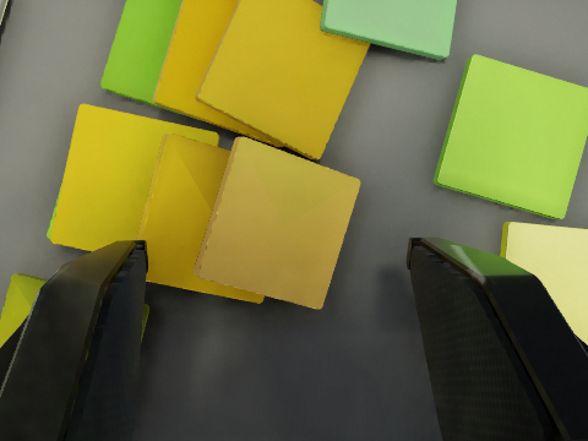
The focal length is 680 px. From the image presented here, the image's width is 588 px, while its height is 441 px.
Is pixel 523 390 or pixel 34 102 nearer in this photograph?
pixel 523 390

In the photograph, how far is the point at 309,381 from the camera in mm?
136

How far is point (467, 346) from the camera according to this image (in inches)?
3.32

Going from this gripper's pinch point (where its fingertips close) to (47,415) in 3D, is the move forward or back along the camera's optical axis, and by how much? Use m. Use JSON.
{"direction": "back", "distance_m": 0.051}

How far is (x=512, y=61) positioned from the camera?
0.455ft

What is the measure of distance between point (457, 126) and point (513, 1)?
29 mm

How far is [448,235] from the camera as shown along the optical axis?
0.452 feet

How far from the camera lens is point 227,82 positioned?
0.404 ft

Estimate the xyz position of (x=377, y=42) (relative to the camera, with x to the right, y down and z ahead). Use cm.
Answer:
(1.6, -3.4, 13.0)

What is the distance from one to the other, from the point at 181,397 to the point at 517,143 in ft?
0.27

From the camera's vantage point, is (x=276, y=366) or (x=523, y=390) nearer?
(x=523, y=390)

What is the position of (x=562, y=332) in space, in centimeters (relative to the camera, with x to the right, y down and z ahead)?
(2.9, 1.2, 7.4)

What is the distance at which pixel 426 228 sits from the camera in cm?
13.7

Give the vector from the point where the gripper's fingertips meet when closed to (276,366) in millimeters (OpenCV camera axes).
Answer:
(-2, 23, 23)

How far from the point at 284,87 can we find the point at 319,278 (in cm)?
3.7

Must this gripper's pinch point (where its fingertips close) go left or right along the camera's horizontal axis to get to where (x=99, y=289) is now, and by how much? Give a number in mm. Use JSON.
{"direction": "left", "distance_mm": 20}

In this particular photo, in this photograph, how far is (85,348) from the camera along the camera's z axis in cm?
6.9

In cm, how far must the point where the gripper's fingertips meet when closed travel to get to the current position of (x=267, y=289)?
1.6

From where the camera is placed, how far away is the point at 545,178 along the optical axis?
13.5cm

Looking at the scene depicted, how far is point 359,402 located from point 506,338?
6.8 centimetres

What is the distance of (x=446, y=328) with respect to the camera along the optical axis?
9.3 cm

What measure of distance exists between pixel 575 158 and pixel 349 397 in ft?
0.21

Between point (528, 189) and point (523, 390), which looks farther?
point (528, 189)

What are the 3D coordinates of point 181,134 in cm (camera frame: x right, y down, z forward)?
(-2.1, -1.6, 12.7)

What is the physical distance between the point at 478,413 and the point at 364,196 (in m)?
0.06
